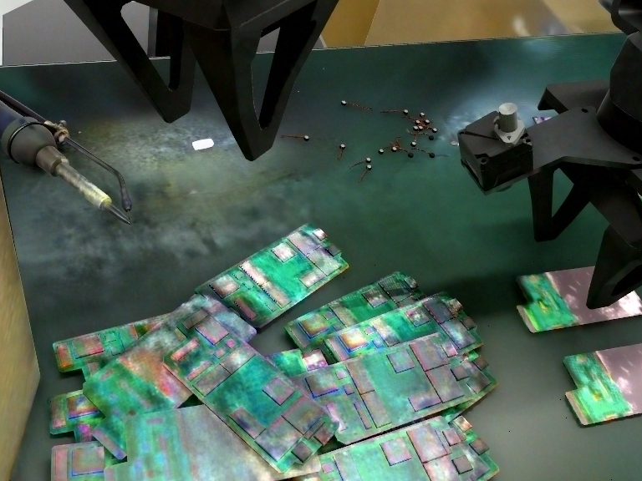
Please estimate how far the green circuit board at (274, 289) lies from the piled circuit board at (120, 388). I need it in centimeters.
10.1cm

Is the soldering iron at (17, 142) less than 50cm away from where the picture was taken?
yep

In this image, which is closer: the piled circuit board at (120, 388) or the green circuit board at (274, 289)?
the piled circuit board

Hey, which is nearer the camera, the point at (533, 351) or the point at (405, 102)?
the point at (533, 351)

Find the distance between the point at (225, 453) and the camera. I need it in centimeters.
27.2cm

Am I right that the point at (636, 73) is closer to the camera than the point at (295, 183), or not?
yep

